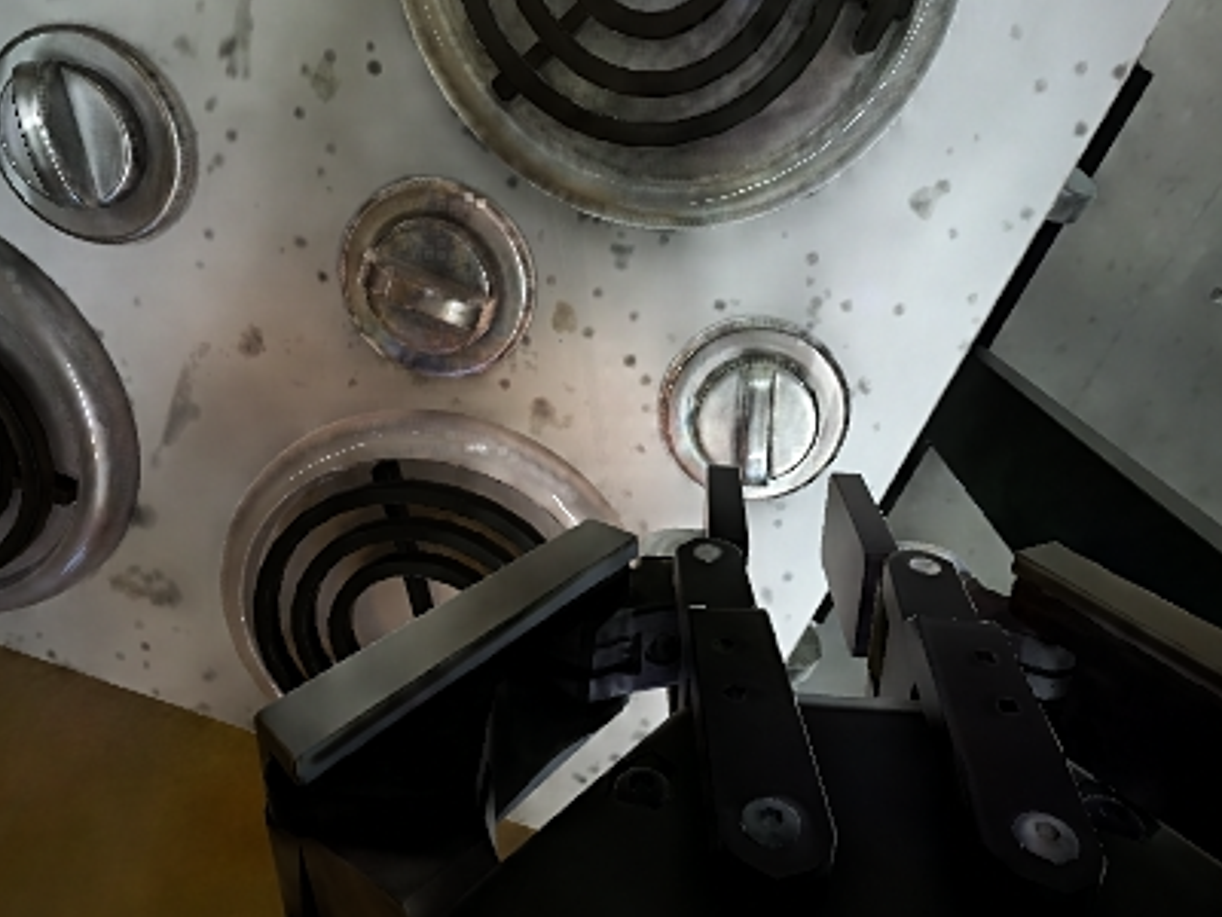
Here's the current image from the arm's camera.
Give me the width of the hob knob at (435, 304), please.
Close to 3.5 centimeters.
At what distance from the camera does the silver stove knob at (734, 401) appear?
The depth is 21.5 centimeters.
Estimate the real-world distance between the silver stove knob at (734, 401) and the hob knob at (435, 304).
They're about 8.2 centimeters apart.
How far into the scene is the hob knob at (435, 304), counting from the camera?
Its depth is about 19.8 centimeters.
